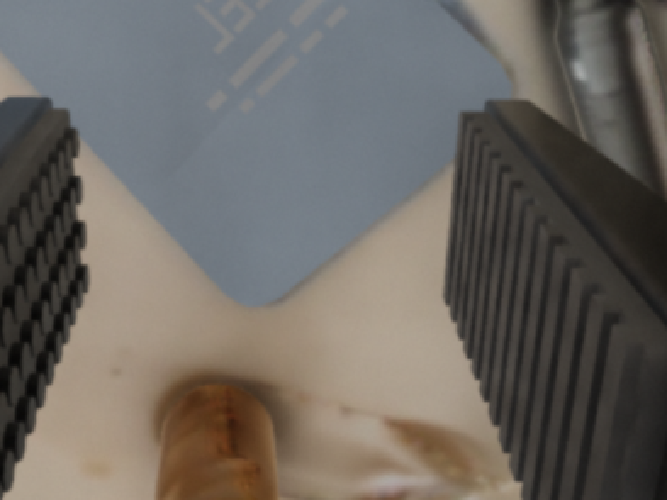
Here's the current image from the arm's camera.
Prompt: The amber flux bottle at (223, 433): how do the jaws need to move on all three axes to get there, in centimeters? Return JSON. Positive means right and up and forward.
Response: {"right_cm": -0.9, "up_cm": -6.7, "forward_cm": 5.9}

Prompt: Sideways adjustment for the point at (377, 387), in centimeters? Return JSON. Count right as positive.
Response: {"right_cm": 2.4}

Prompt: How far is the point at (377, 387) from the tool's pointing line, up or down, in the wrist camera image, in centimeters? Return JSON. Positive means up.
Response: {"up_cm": -7.1}

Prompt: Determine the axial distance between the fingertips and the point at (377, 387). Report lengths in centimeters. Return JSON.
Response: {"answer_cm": 8.2}

